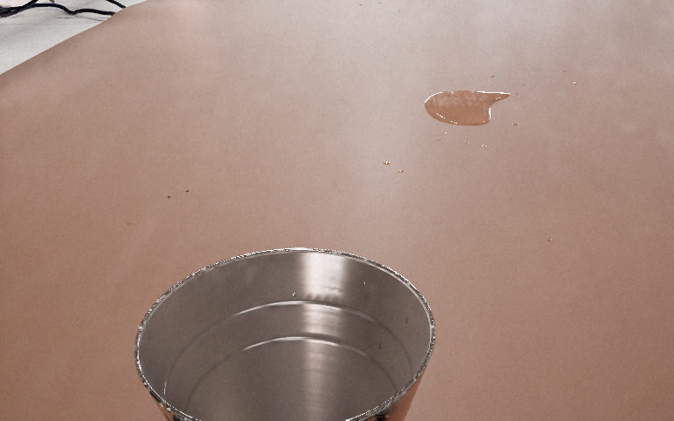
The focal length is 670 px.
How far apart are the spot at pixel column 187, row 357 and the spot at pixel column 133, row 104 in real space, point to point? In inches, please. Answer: 19.8
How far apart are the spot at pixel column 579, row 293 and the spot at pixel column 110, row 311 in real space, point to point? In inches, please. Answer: 8.7
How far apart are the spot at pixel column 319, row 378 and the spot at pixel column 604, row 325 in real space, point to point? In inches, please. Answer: 7.9
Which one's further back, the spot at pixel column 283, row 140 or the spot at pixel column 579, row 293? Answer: spot at pixel column 283, row 140
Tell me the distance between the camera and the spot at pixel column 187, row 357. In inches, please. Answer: 4.6
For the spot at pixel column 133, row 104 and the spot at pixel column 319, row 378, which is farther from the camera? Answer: spot at pixel column 133, row 104
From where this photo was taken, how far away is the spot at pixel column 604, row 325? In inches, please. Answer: 11.5
